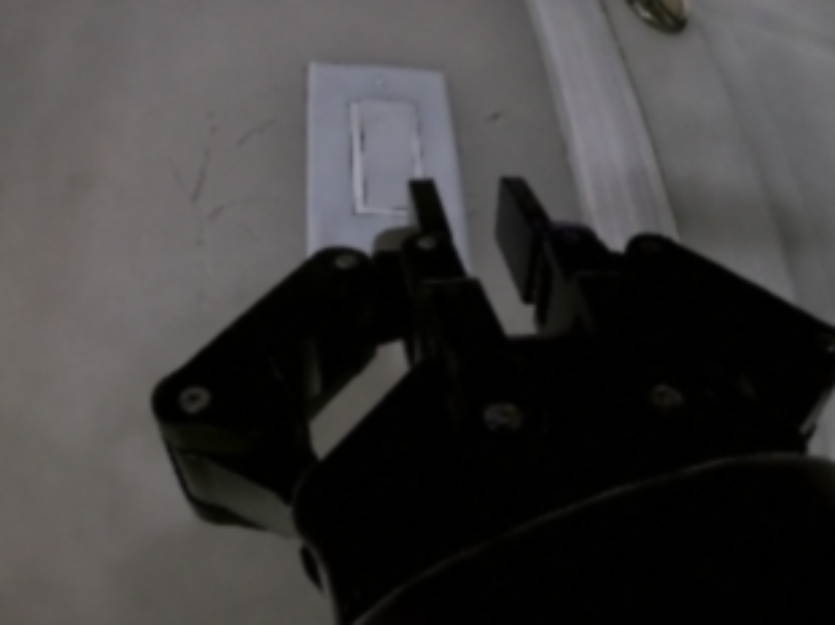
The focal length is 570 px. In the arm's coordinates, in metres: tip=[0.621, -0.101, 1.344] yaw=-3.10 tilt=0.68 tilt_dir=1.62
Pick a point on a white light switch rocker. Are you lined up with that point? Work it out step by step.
White light switch rocker: pixel (386, 141)
Where the gripper would land if lowered straight down: above the picture
Offset right in the picture ≈ -0.017 m
Offset up in the picture ≈ -0.085 m
Picture right, in the arm's axes = (cos(yaw), sin(yaw)) = (cos(-3.10), sin(-3.10)) = (-0.999, -0.042)
Picture up, in the arm's axes = (-sin(yaw), cos(yaw)) = (0.042, -0.999)
Move = offset right * picture right + offset up * picture up = -0.017 * (-0.999, -0.042) + (-0.085) * (0.042, -0.999) = (0.013, 0.086) m
Goal = tip + move = (0.621, -0.101) + (0.013, 0.086) = (0.634, -0.015) m
Distance to move = sqrt(0.013^2 + 0.086^2) = 0.087 m
Lined up (within 0.02 m)? 0.087 >= 0.02, so no
